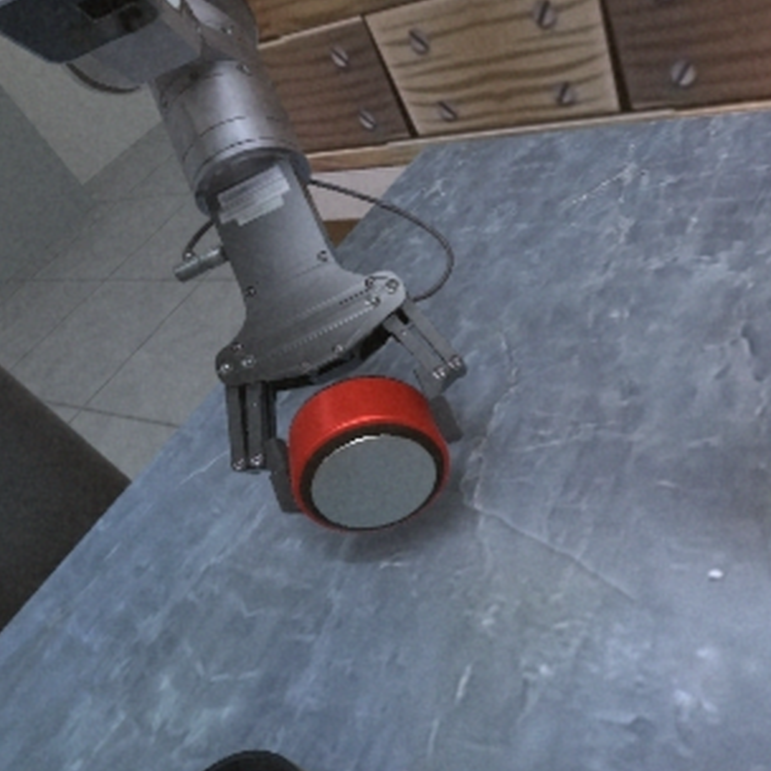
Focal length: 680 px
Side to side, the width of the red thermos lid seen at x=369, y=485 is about 63 mm.
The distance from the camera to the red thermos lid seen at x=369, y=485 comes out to 277 mm.
